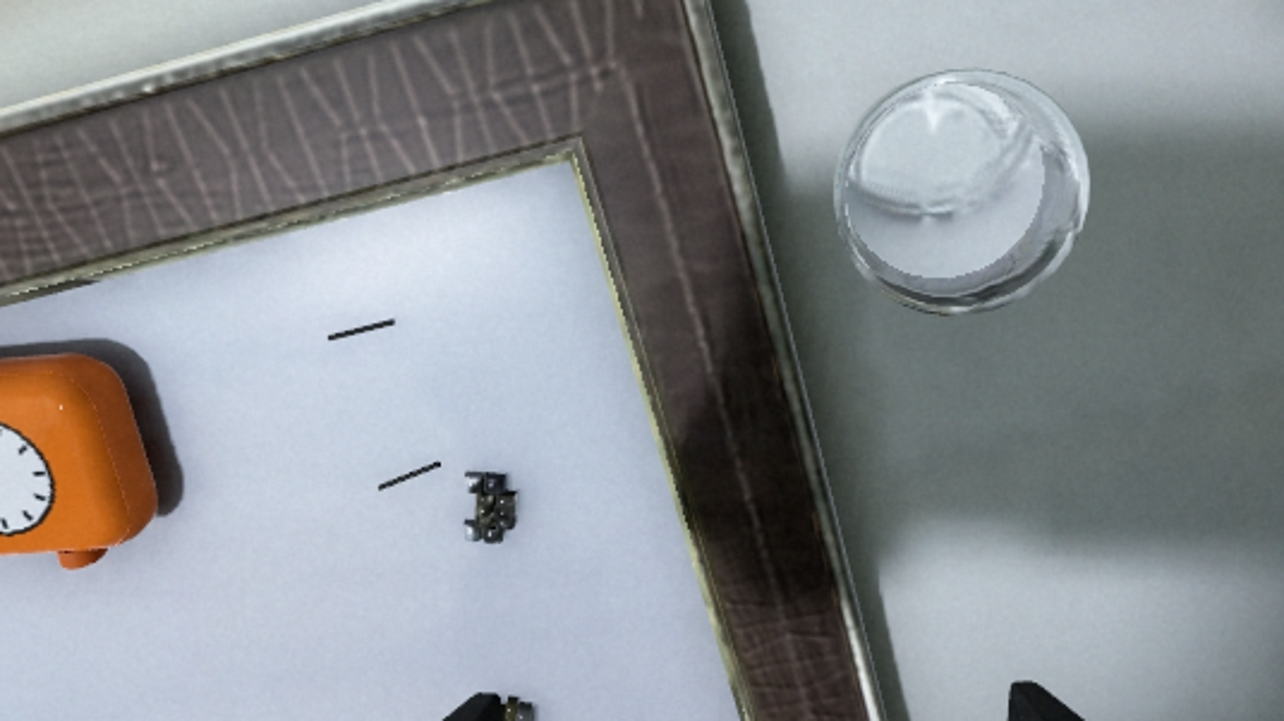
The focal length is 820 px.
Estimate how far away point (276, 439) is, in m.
0.148
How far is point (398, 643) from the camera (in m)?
0.159
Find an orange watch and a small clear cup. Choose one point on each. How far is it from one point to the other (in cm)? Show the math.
Orange watch: at (68, 439), depth ≈ 13.5 cm
Small clear cup: at (1009, 207), depth ≈ 13.5 cm
Offset across the image ≈ 16.0 cm
Depth offset = 13.5 − 13.5 = 0.0 cm
Distance = √(offset across the image² + depth offset²) = √(16.0² + 0.0²) = 16.0 cm
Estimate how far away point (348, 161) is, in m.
0.128
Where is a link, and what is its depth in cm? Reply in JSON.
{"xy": [499, 509], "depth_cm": 14.8}
